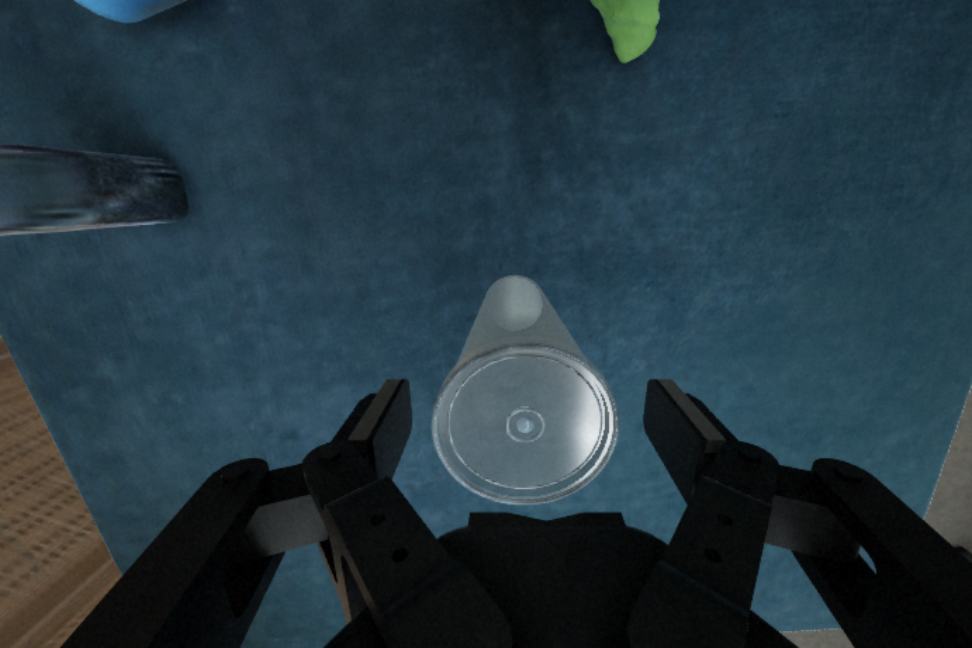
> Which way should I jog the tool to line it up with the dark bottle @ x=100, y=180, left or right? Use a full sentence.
The dark bottle @ x=100, y=180 is positioned to the gripper's left.
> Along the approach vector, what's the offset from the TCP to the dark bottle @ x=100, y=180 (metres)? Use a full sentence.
The forward offset of the dark bottle @ x=100, y=180 from the gripper's fingertips along the gripper's axis is 0.068 metres.
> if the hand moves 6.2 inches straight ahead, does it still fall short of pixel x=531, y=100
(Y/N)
N
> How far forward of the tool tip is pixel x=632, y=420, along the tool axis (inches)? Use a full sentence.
In the pointing direction, the distance still to close between the jaws and pixel x=632, y=420 is 4.7 inches.
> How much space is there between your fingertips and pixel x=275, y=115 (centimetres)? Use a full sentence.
The separation between the fingertips and pixel x=275, y=115 measures 22.1 centimetres.
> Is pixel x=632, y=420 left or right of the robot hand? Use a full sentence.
In this image, pixel x=632, y=420 sits on the gripper's right.
